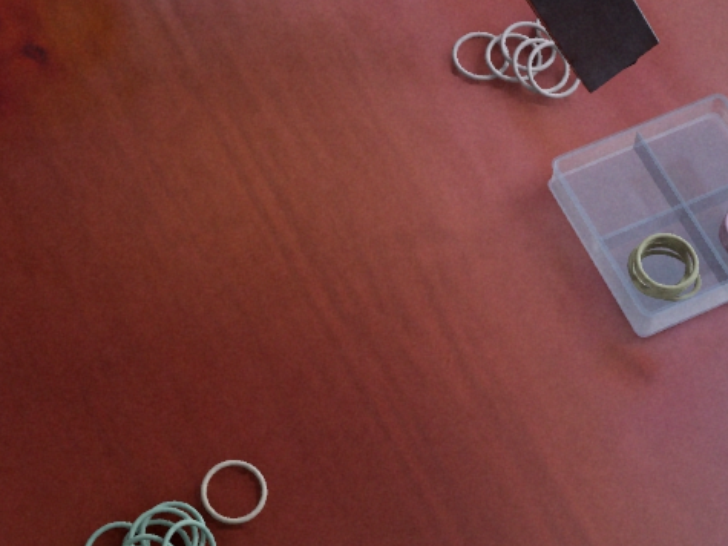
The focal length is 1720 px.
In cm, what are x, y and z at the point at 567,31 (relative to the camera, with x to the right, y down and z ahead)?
(5.6, -6.6, 47.1)

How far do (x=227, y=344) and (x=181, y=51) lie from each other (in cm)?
11.8

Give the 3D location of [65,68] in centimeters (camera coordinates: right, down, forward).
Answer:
(-10.5, -7.2, 60.4)

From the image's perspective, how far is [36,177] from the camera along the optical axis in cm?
58.2

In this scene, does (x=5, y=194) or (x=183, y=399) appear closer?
(x=183, y=399)

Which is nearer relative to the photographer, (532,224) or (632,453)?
(632,453)

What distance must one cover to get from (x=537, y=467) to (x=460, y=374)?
3.9cm

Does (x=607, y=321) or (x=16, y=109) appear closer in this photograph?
(x=607, y=321)

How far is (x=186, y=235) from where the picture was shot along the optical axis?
570mm

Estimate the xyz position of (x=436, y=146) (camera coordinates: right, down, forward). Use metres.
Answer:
(0.025, -0.043, 0.586)

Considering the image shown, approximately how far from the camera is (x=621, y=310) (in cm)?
55.4

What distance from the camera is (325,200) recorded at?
1.890ft

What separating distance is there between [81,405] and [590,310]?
16.5 centimetres

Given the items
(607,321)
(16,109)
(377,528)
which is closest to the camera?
(377,528)

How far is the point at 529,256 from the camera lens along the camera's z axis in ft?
1.852

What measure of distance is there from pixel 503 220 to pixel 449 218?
0.70 inches

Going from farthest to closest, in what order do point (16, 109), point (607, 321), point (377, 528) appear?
point (16, 109) > point (607, 321) > point (377, 528)

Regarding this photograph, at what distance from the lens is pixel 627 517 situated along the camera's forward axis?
520 millimetres

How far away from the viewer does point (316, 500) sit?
1.718 feet

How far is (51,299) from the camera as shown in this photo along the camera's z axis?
0.559 m

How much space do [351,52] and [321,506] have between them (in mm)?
170

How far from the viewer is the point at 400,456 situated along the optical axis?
0.530 m

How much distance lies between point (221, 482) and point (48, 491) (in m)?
0.053
